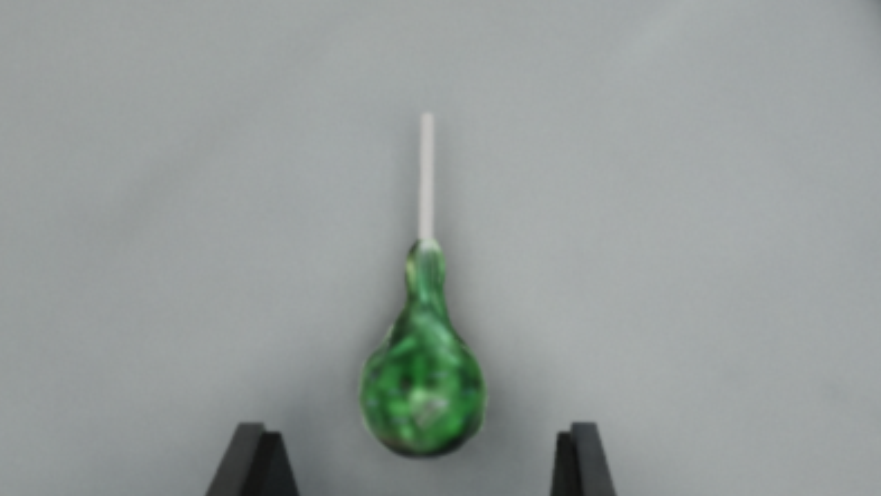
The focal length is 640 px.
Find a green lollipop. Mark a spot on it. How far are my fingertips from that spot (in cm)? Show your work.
Where the fingertips would meet: at (420, 472), depth ≈ 11.4 cm
Green lollipop: at (421, 365), depth ≈ 13.3 cm
Ahead = object depth − fingertip depth = 13.3 − 11.4 = 1.9 cm
Right of the fingertips ≈ -0.2 cm
Down from the fingertips ≈ -1.8 cm
Total distance = √(ahead² + right² + down²) = √(1.9² + (-0.2)² + (-1.8)²) = 2.6 cm
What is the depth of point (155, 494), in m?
0.160
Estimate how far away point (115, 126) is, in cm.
15.4
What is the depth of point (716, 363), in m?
0.159
